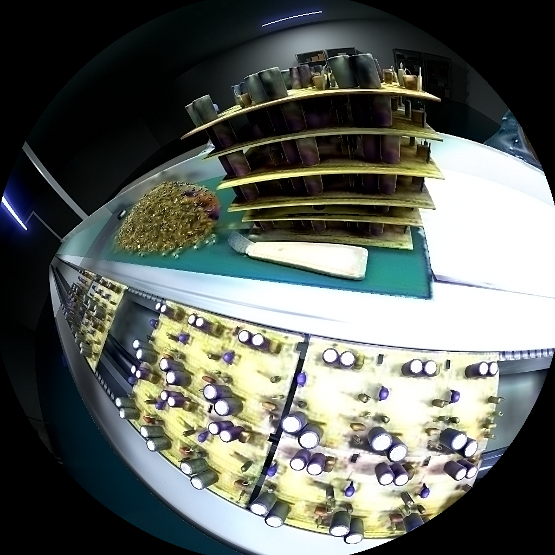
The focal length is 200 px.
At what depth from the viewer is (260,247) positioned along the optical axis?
0.570 ft

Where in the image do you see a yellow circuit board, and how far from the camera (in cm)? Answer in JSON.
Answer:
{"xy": [335, 374], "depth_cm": 11.1}

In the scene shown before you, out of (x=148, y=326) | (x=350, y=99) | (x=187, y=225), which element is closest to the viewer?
(x=350, y=99)

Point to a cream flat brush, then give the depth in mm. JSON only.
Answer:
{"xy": [316, 253], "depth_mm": 151}

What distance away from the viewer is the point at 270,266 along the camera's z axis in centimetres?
16.9

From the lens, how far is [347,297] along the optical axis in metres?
0.135

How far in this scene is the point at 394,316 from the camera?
0.116m

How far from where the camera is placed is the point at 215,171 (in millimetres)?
305

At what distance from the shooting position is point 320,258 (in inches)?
5.79

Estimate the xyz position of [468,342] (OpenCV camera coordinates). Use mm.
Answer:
(132, 45, 86)

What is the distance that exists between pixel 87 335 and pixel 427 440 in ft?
1.478

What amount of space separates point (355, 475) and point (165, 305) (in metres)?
0.200

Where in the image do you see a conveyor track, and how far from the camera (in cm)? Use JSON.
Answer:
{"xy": [409, 325], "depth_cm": 10.9}

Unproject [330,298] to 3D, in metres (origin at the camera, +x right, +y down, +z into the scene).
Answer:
(0.038, 0.015, 0.138)

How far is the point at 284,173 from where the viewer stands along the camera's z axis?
0.370ft

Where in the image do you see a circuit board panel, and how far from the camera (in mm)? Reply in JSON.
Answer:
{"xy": [240, 444], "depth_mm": 100}

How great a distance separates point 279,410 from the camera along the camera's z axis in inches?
4.27

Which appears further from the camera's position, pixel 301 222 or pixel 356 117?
pixel 301 222

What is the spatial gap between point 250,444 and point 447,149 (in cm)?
36.4

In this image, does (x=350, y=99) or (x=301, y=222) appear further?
(x=301, y=222)

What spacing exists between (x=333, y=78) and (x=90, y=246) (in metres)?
0.790
